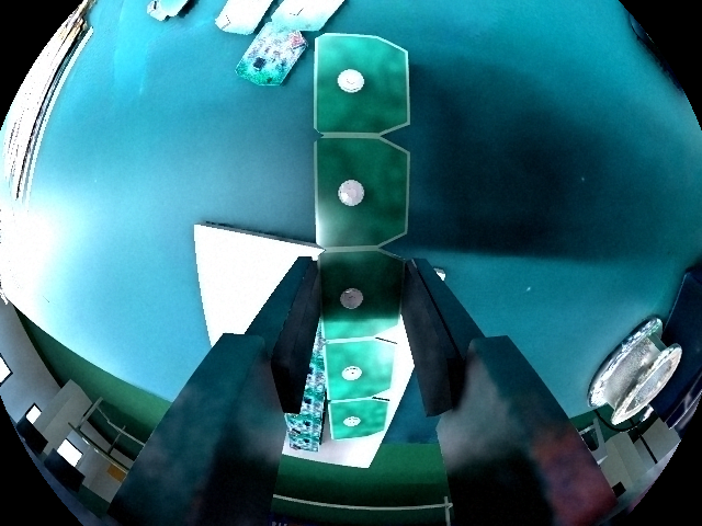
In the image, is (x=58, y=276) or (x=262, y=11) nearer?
(x=262, y=11)

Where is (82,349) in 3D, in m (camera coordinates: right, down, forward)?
(-0.367, 0.118, 0.201)

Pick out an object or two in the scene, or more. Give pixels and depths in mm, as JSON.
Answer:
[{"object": "empty spool", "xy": [621, 375], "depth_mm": 116}]

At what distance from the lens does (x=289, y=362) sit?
3.6 cm

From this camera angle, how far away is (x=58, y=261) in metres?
0.143

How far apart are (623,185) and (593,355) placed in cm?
13.4

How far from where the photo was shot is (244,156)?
0.100 metres

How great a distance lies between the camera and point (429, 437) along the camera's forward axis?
175 mm

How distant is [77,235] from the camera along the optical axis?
0.416ft

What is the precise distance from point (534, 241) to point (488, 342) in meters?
0.103

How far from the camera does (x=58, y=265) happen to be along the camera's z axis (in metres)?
0.146

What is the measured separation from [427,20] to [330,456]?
306 millimetres

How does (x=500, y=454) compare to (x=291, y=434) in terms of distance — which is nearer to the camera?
(x=500, y=454)

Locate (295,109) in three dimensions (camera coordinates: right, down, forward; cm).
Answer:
(-2.3, -6.3, 9.1)

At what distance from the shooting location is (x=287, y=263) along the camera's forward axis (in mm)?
113

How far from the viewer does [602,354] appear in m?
0.132

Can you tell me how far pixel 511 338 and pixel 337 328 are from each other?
115mm

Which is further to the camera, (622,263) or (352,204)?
(622,263)
